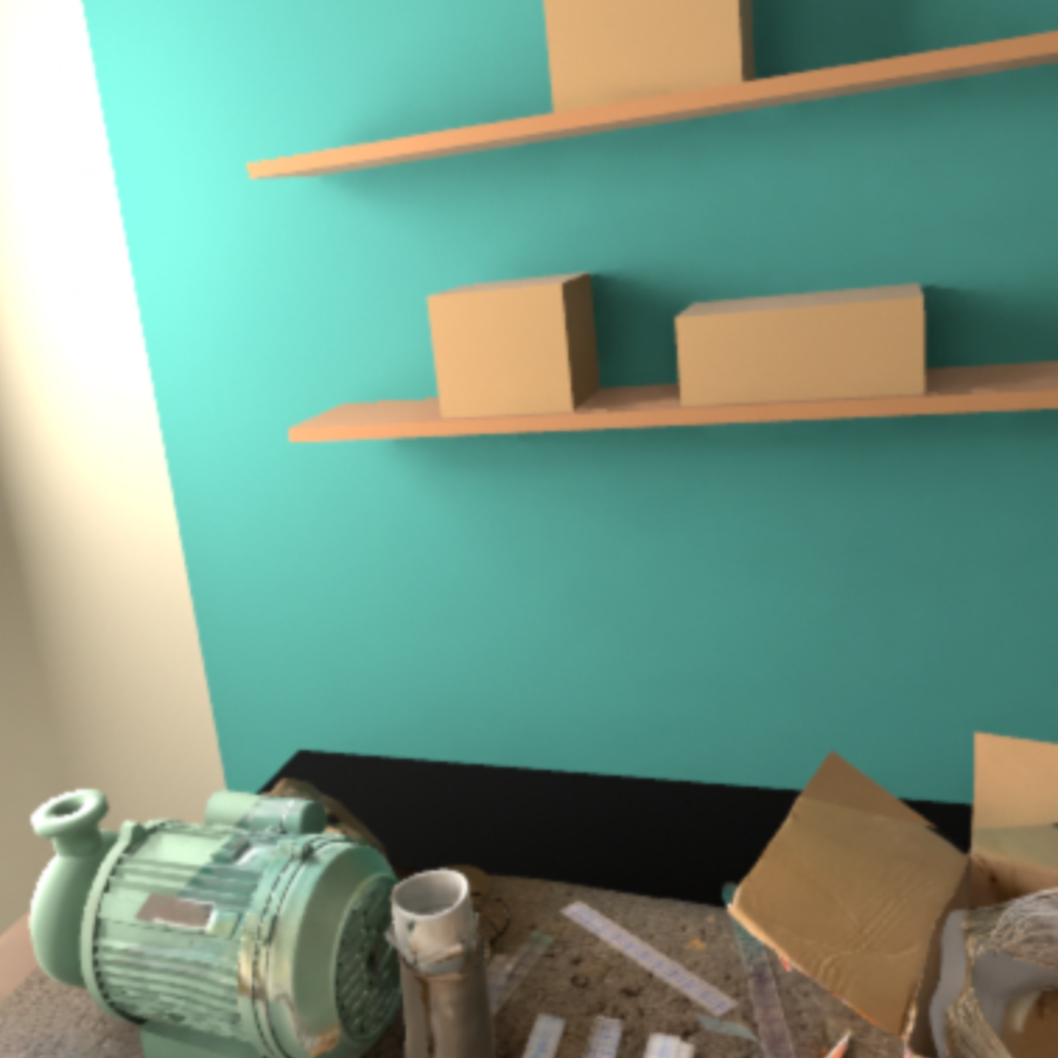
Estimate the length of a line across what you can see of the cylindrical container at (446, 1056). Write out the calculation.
Physical size ≈ 7.6 cm
Edges: (403, 984), (486, 971)
Size in pixels = √((486 − 403)² + (984 − 971)²) = 84 px
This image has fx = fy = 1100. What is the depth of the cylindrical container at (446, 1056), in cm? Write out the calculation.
Distance = focal length × physical size / size in pixels = 1100 × 7.6 / 84 = 99.5 cm
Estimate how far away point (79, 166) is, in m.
1.957
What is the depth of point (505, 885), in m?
1.281
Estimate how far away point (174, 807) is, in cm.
229.7
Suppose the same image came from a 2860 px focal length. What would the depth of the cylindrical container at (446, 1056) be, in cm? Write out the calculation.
Distance = focal length × physical size / size in pixels = 2860 × 7.6 / 84 = 258.8 cm
